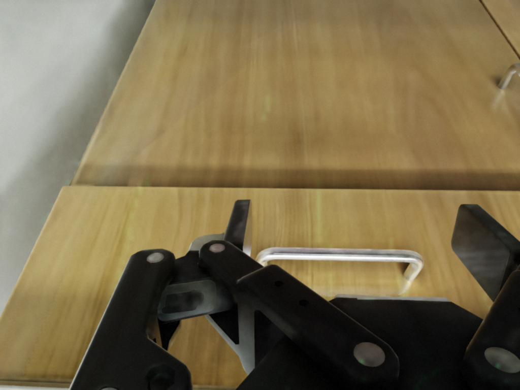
Tell me the sideways distance I'd have to cover to line up with the point at column 246, row 104. Tell me briefly.

Just about 6.9cm left.

How far should the end effector advance along its axis to be level with the point at column 40, row 78? Tell me briefly.

Close to 24.5cm.

If the gripper moves 6cm in the direction it points, is it still short of the point at column 416, row 259, or not?

No

how much do we translate the arm in the plane normal to the approach direction to target the point at column 416, row 259
Reply in plain English.

Needs 5.4cm right and 5.4cm down to point at the point at column 416, row 259.

To point the jaws dead-on at the point at column 40, row 78, how much should they move horizontally and vertically in the gripper's own frame? Answer in a sentence.

Move 29.5cm left and 2.9cm up to align with the point at column 40, row 78.

In the approach direction, what's the distance between the fingertips and the point at column 246, row 104? Tell me briefly.

23.2cm more.

In the gripper's own coordinates, how far up or down is the point at column 246, row 104 from its approach axis? Tell me briefly.

Estimate: 0.6cm up.

